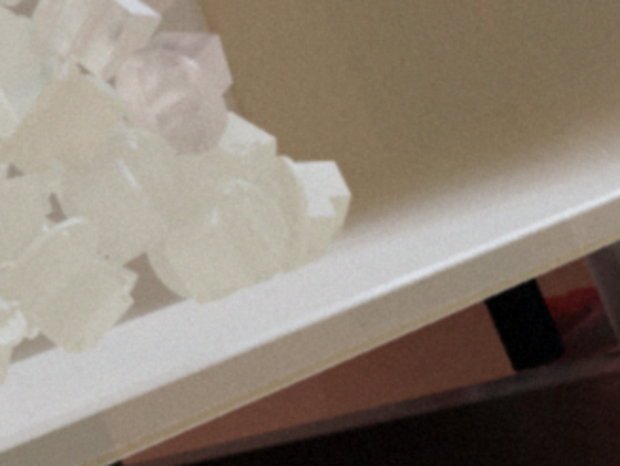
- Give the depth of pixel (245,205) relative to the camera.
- Roughly 12 inches from the viewpoint.
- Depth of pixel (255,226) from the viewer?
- It's about 12 inches away.
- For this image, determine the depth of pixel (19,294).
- Around 10 inches.
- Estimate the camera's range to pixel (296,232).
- It's about 12 inches away.
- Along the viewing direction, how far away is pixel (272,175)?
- 13 inches from the camera.
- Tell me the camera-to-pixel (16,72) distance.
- It's about 12 inches away.
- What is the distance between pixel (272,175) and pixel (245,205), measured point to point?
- Close to 1 inch.
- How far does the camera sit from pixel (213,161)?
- Maybe 12 inches.
